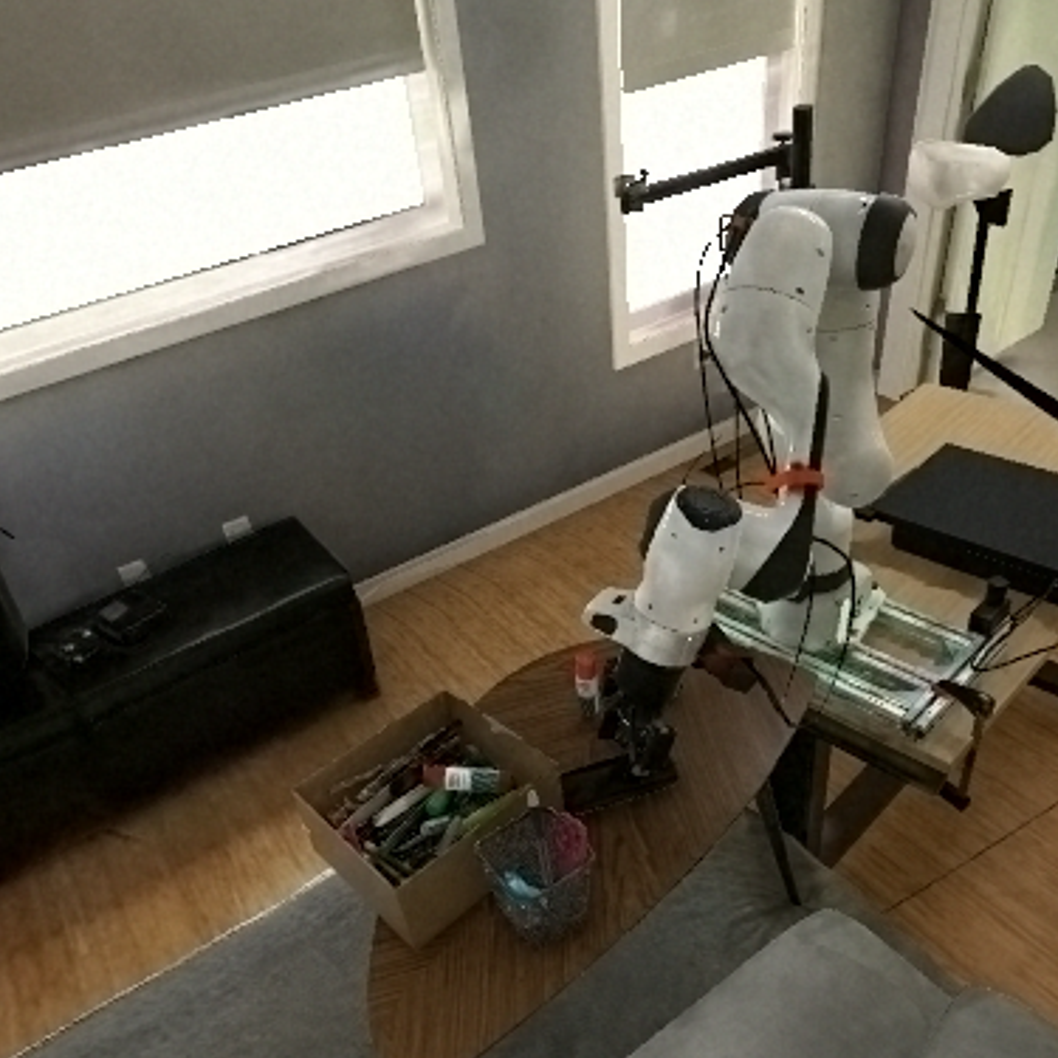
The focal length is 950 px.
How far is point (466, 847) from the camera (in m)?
1.008
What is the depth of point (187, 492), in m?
2.641
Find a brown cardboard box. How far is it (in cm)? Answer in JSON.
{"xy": [441, 887], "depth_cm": 100.6}
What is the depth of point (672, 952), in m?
1.525
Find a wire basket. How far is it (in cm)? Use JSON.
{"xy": [576, 912], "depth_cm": 103.7}
